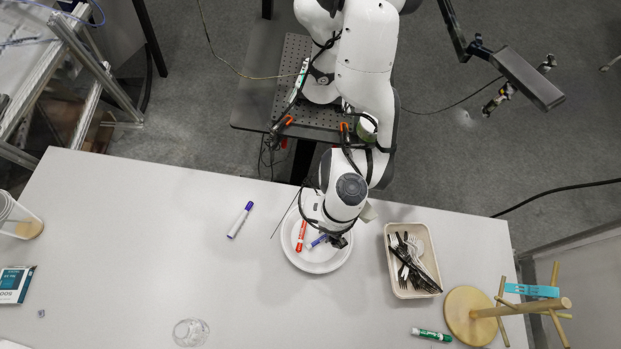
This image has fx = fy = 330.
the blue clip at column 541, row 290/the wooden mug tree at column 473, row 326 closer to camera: The blue clip.
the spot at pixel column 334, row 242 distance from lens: 948 mm.
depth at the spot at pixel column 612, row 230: 1311 mm.
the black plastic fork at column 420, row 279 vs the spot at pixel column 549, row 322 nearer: The black plastic fork at column 420, row 279.
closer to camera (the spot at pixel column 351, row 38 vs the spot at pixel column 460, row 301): The spot at pixel column 351, row 38.
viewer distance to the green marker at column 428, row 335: 922 mm.
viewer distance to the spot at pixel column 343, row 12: 614 mm.
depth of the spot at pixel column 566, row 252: 1528 mm.
